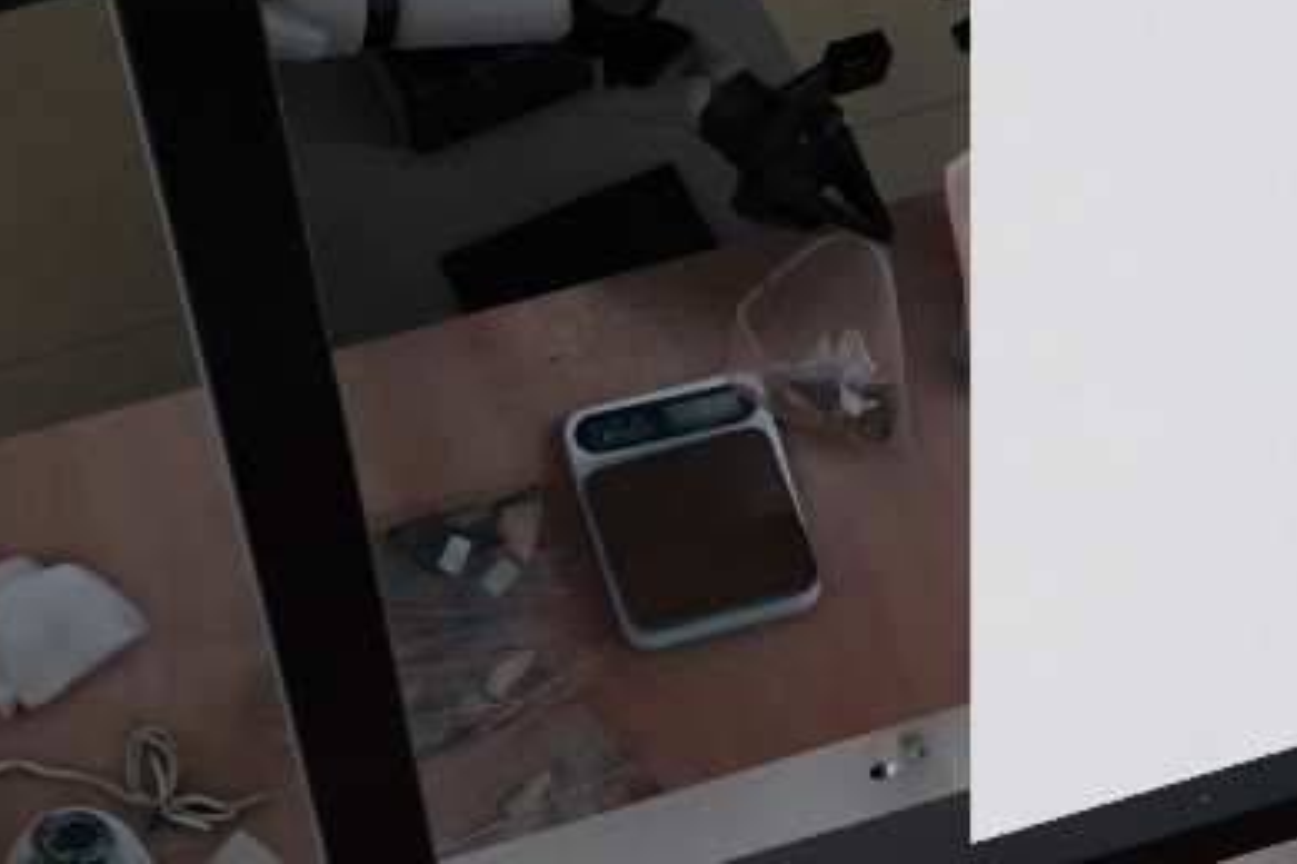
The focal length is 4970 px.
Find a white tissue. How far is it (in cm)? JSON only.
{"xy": [58, 625], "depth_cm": 320.8}
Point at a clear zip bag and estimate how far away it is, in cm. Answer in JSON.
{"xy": [801, 365], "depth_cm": 320.4}
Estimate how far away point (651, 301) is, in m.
3.337
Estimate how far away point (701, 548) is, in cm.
319.2
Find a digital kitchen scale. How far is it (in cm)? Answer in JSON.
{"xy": [658, 472], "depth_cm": 322.7}
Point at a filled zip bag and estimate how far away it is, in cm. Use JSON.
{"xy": [471, 535], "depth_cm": 319.5}
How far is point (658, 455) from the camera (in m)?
3.234
